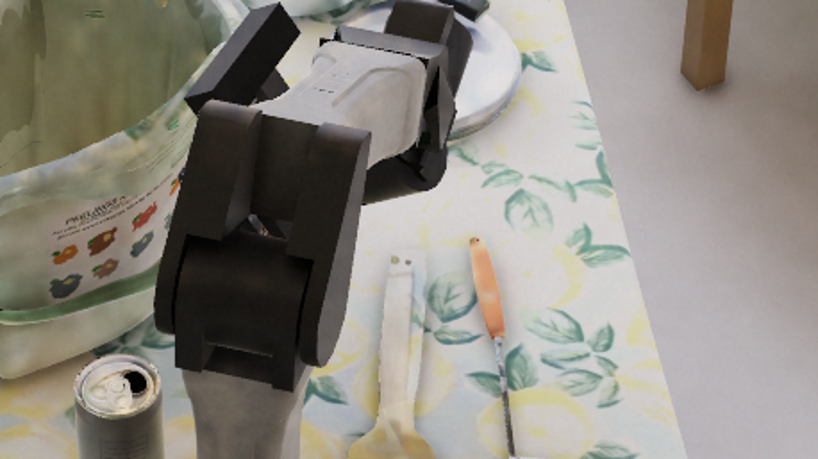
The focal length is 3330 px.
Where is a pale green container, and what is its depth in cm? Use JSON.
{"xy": [136, 75], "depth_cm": 242.3}
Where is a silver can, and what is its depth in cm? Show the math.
Position in the image: (104, 399)
Edges: (75, 420), (164, 416)
Size in the image = √((164 - 75)² + (420 - 416)²) = 89 px
Real size ≈ 5.7 cm
Distance from the camera = focal length · real size / size in the image = 3330 · 5.7 / 89 = 213.3 cm
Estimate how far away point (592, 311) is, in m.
2.434
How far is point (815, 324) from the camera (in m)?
3.501
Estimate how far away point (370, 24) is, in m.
2.625
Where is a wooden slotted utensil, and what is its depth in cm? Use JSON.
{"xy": [377, 452], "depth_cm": 231.0}
